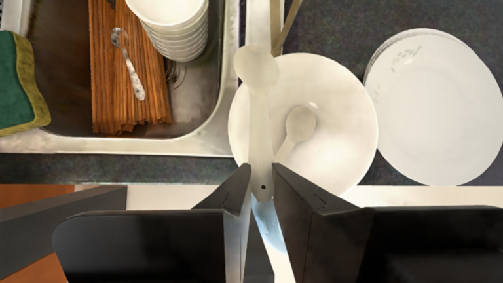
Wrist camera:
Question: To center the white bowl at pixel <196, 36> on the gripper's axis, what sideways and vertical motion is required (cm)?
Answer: left by 8.4, up by 10.2

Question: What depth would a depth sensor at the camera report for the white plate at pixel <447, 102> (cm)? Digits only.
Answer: 27.6

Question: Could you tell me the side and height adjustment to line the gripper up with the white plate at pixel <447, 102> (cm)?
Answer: right by 27.1, up by 0.8

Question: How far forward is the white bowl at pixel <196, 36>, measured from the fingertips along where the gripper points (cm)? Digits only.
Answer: 28.8

